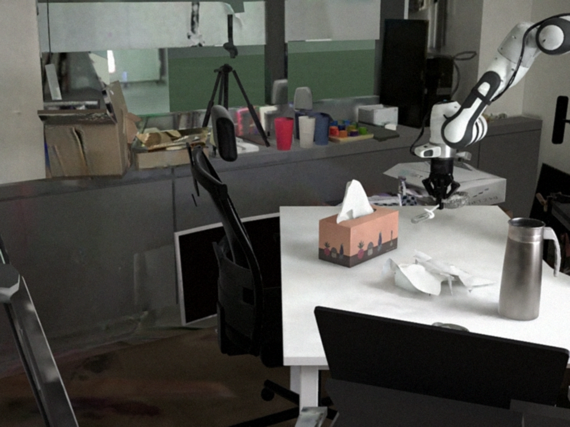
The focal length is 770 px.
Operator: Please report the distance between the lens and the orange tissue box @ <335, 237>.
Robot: 218 cm
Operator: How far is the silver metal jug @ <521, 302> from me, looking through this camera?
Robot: 181 cm
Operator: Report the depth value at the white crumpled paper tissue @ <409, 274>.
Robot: 198 cm
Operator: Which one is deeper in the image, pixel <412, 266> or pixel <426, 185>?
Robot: pixel <426, 185>
